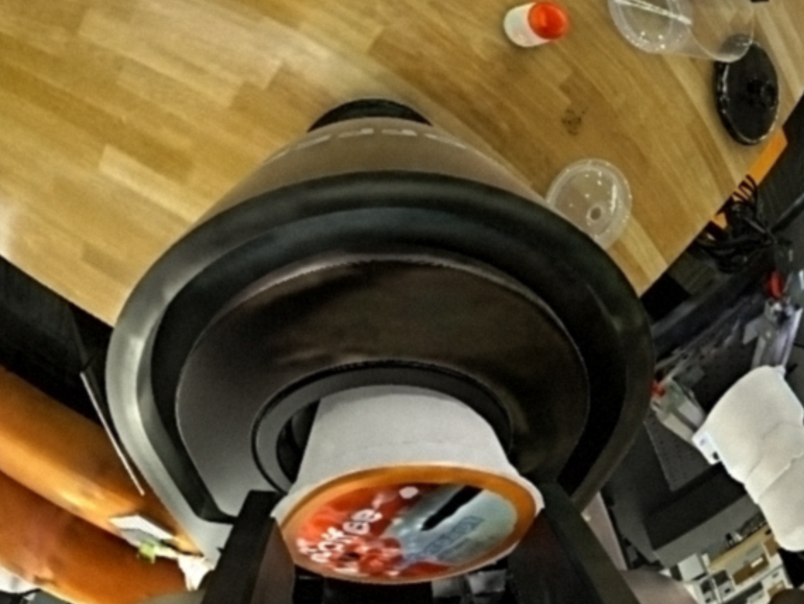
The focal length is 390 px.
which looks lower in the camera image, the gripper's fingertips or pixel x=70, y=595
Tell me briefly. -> In the camera image, pixel x=70, y=595 appears lower than the gripper's fingertips.
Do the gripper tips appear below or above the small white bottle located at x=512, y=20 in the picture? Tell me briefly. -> In the picture, the gripper tips are below the small white bottle located at x=512, y=20.
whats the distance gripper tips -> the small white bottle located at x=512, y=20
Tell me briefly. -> 313 mm away.
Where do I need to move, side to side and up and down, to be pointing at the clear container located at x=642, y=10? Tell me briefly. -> That's 190 mm right and 242 mm up.
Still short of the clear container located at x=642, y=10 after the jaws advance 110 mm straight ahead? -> Yep
